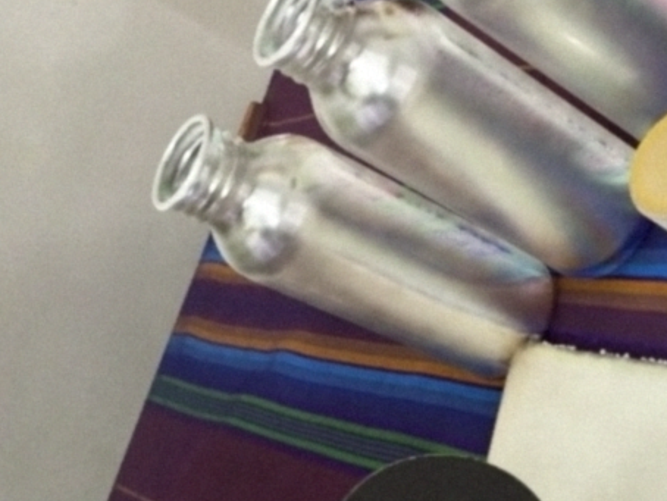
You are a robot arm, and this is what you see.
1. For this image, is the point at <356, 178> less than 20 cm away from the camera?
no
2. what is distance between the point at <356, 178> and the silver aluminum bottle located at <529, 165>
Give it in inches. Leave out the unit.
2.4
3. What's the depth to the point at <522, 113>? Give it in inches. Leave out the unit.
13.2
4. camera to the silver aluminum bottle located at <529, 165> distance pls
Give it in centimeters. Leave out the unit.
33.9
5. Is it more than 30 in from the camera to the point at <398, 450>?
no
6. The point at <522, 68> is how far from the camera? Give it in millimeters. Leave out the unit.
475
